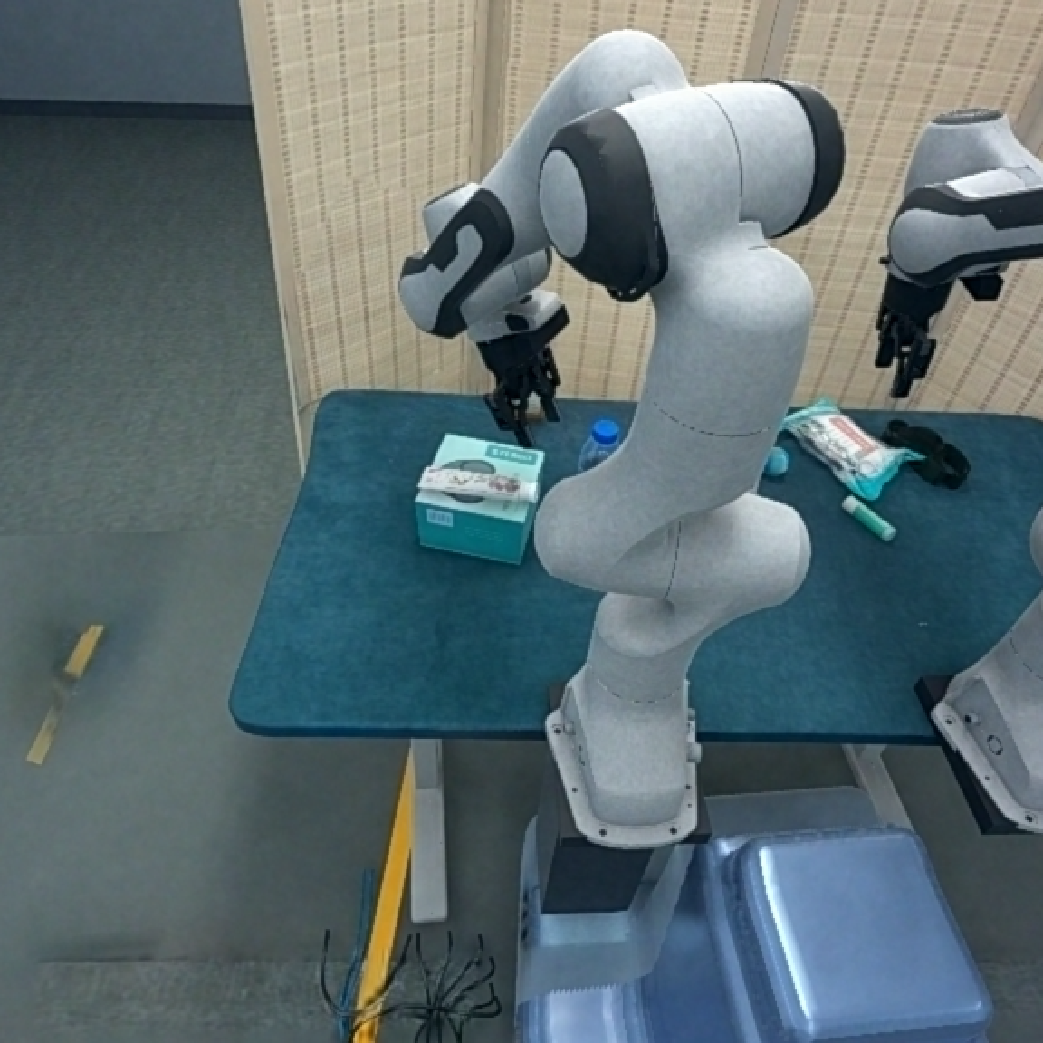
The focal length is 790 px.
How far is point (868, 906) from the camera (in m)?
0.832
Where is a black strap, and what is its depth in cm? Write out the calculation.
Position in the image: (908, 435)
Opposite edges: (887, 423), (963, 480)
Size in the image = sqrt((963 - 887)^2 + (480 - 423)^2) = 95 px
Physical size ≈ 16.8 cm
Depth = focal length * physical size / size in the image = 790 * 16.8 / 95 = 139.7 cm
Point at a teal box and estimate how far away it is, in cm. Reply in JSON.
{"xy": [437, 520], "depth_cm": 116.1}
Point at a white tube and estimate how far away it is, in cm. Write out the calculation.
Position in the image: (522, 491)
Opposite edges: (422, 477), (537, 492)
Size in the image = sqrt((537 - 422)^2 + (492 - 477)^2) = 116 px
Physical size ≈ 17.6 cm
Depth = focal length * physical size / size in the image = 790 * 17.6 / 116 = 119.9 cm
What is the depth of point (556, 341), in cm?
178.5
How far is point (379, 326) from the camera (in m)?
1.569
